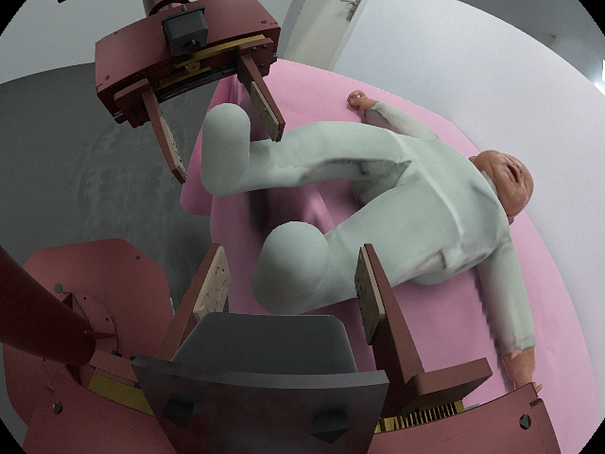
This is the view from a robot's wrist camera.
[INFO] farther one between pixel (502, 333) and pixel (277, 33): pixel (502, 333)
[INFO] farther one between the baby doll at (386, 163) and pixel (259, 151): the baby doll at (386, 163)
[INFO] farther one between pixel (286, 323) and pixel (198, 318): pixel (198, 318)
[INFO] farther one between pixel (444, 232) and pixel (426, 305): pixel (426, 305)
[INFO] true distance the baby doll at (386, 163) to pixel (198, 318): 175 millimetres
[INFO] d(pixel (286, 323), pixel (259, 151)): 147 millimetres
